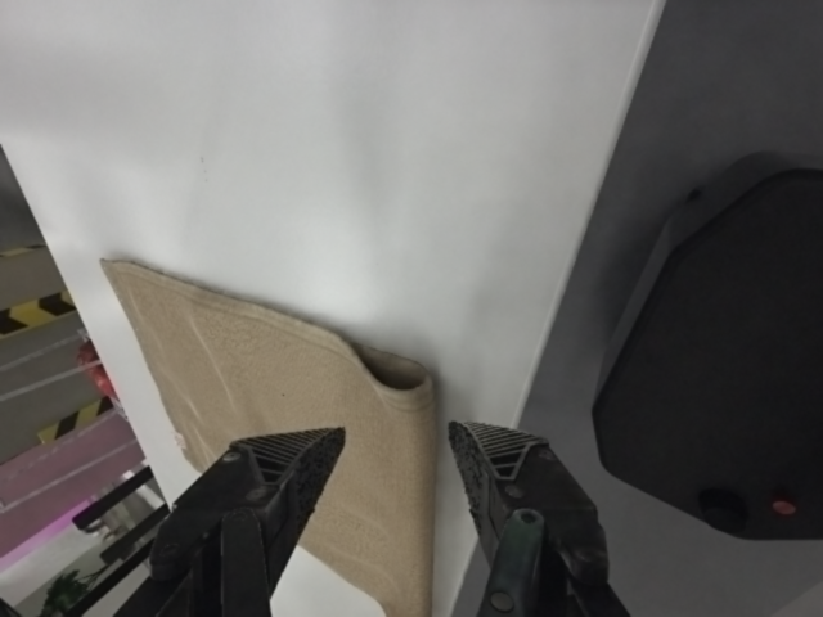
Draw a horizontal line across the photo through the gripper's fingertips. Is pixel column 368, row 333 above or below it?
Above
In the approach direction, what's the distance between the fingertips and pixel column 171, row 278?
15.3 centimeters
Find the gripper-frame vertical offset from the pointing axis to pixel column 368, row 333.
Up 3.4 centimeters
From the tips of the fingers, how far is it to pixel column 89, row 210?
39.2 centimeters
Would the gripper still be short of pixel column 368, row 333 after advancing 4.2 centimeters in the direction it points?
Yes
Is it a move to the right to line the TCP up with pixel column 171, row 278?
No
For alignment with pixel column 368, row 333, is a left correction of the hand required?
Yes
